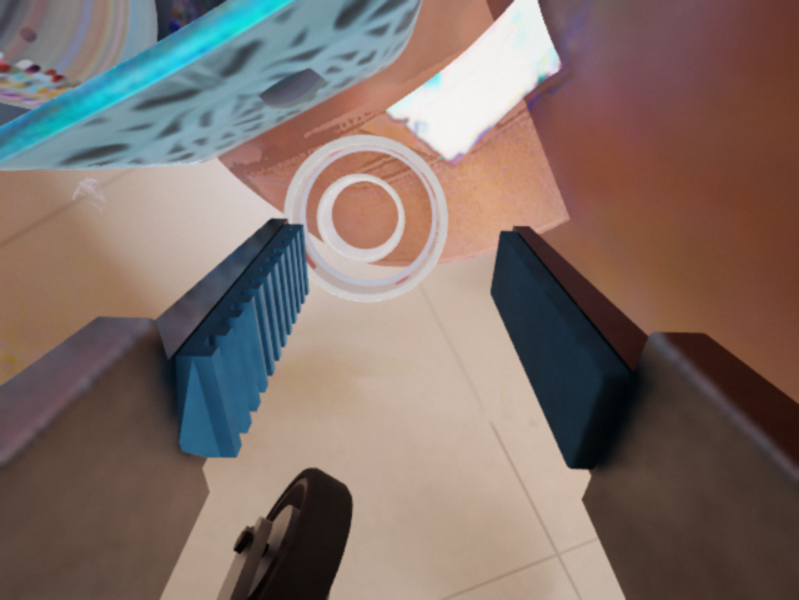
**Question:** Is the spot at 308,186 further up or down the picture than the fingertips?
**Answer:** Up.

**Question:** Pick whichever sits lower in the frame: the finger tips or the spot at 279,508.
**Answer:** The spot at 279,508.

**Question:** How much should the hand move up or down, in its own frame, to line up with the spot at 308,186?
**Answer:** 1.5 cm down.

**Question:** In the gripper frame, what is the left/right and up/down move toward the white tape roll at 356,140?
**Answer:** 2.0 cm to the left and 1.2 cm up.

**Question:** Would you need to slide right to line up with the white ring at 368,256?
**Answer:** No.

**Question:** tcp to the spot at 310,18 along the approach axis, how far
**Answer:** 4.4 cm.

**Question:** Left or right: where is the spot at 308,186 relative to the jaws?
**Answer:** Left.

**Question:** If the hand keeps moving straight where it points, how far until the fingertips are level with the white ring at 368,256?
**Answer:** 11.1 cm.

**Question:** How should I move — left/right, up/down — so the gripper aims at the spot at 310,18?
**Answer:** 2.3 cm to the left and 5.0 cm up.

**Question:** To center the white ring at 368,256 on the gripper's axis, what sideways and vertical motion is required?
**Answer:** 1.6 cm to the left and 4.5 cm down.

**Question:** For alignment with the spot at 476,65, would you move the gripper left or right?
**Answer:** Right.

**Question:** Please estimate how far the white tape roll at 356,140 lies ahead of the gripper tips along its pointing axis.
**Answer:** 11.7 cm.

